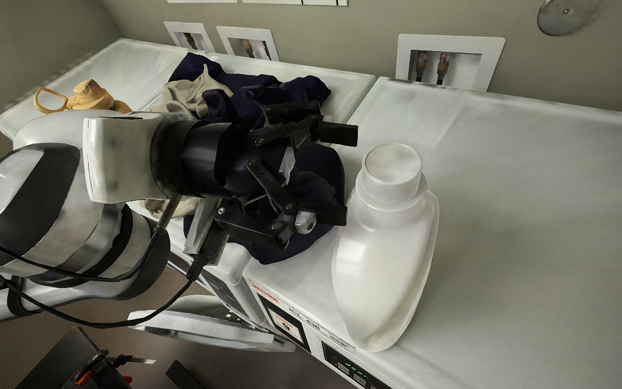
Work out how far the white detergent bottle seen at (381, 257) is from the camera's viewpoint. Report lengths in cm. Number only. 23.5
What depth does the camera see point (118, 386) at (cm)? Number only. 79.5
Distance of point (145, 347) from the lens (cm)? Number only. 160.2
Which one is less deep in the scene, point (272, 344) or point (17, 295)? point (17, 295)
